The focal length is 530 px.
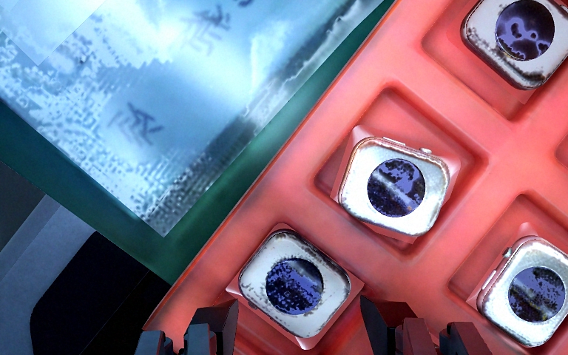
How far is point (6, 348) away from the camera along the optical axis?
73.7 centimetres

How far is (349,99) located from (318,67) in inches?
1.27

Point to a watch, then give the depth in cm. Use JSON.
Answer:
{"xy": [523, 264], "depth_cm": 24.0}

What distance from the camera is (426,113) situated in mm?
234

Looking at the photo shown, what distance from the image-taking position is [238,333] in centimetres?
24.7

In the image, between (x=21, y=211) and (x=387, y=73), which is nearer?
(x=387, y=73)

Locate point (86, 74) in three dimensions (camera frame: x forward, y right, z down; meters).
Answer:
(0.251, -0.093, -0.048)

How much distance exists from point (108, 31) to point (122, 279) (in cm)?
53.6

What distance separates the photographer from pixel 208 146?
0.837 ft

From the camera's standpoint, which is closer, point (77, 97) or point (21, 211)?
point (77, 97)

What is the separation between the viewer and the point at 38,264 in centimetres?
72.6

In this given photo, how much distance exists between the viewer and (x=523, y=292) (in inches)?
9.43

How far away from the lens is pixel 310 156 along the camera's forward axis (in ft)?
0.757

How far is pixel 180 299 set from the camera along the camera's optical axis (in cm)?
23.6

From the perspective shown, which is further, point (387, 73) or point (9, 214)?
point (9, 214)

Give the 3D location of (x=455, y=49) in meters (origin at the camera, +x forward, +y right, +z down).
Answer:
(0.240, 0.077, -0.058)

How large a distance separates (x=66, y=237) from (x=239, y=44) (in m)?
0.563

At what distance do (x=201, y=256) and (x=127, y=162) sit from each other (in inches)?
2.38
